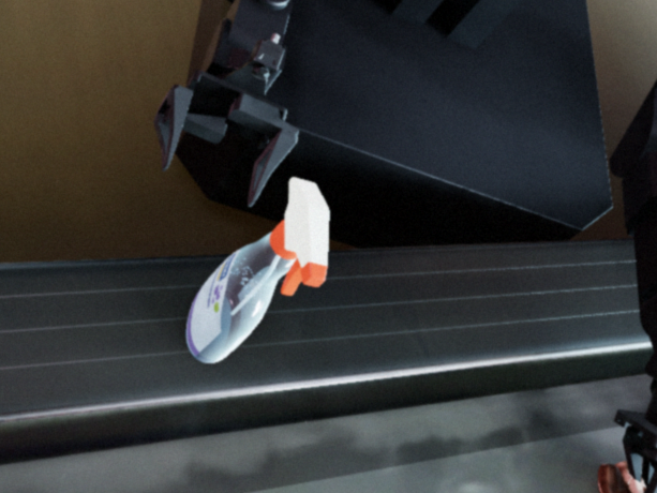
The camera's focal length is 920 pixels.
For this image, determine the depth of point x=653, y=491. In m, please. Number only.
1.0
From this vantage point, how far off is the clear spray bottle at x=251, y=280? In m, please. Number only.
0.8
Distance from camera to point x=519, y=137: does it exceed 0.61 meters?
yes
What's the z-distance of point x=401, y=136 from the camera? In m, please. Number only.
1.2
